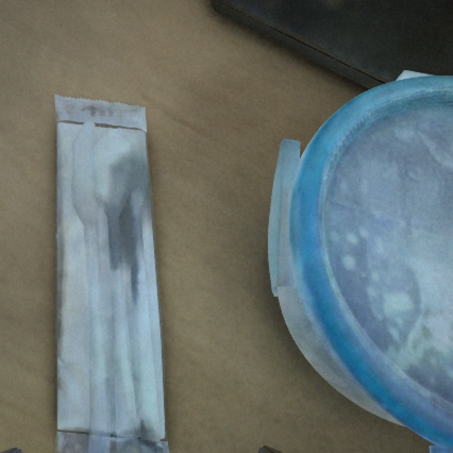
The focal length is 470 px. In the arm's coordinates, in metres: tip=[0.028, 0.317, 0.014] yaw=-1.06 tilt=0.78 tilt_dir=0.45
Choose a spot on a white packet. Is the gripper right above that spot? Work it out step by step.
White packet: at (97, 401)
Going straight down, the gripper lands at: (133, 436)
Gap right in the image ≈ -0.017 m
Gap up in the image ≈ 0.015 m
Image right, in the arm's axes = (cos(yaw), sin(yaw)) = (cos(-1.06), sin(-1.06)) = (0.489, -0.872)
Image up, in the arm's axes = (-sin(yaw), cos(yaw)) = (0.872, 0.489)
Move = gap right × image right + gap up × image up = -0.017 × (0.489, -0.872) + 0.015 × (0.872, 0.489) = (0.005, 0.022) m
Target = tip + move = (0.028, 0.317) + (0.005, 0.022) = (0.033, 0.339) m
Distance to move = √(0.005² + 0.022²) = 0.023 m
Lined up (within 0.02 m)? 0.023 ≥ 0.02, so no
